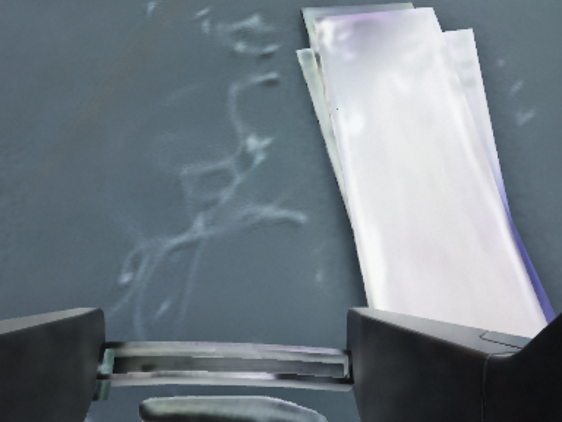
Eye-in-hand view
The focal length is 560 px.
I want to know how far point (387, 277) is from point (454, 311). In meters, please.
0.020 m.

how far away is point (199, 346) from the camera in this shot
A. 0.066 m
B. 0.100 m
B

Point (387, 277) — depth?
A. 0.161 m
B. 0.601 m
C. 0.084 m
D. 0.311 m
A

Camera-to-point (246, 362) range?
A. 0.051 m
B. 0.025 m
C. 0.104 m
C

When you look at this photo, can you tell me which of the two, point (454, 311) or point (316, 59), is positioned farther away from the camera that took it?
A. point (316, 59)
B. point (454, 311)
A

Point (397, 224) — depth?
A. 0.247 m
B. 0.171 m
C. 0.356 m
B

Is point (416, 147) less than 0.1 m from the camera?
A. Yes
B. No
B

